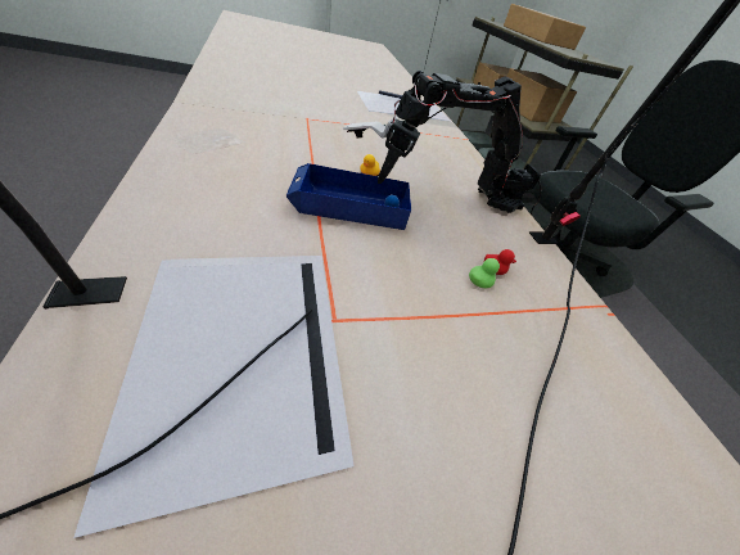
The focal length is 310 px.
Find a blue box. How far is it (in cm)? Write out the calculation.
Pixel: (365, 203)
Opposite edges: (290, 185), (411, 208)
Size in the image = √((411 − 290)² + (208 − 185)²) = 123 px
Physical size ≈ 21.8 cm
Distance = focal length × physical size / size in the image = 310 × 21.8 / 123 = 54.9 cm
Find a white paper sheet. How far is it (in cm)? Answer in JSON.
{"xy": [383, 100], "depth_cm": 107.6}
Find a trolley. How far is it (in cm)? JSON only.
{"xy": [571, 58], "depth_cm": 164.1}
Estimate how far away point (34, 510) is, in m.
0.237
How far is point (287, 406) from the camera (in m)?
0.325
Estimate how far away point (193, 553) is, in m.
0.240
